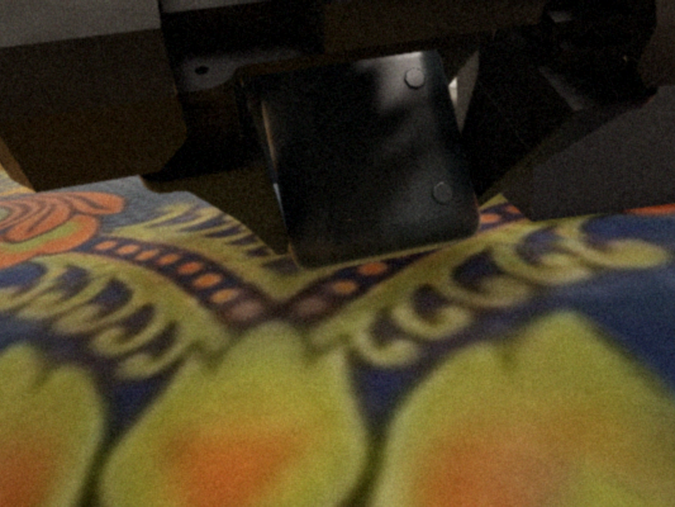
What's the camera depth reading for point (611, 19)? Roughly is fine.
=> Point (611, 19) is at a depth of 14 centimeters.
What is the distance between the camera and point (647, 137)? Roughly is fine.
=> The distance from the camera to point (647, 137) is 23 centimeters.
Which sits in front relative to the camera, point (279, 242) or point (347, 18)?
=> Of point (279, 242) and point (347, 18), the one in front from the camera's view is point (347, 18).
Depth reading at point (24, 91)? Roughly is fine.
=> The camera sees point (24, 91) at a depth of 9 centimeters.
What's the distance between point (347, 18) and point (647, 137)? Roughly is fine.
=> The real-world distance between point (347, 18) and point (647, 137) is approximately 19 centimeters.
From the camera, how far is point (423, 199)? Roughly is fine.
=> The camera sees point (423, 199) at a depth of 17 centimeters.
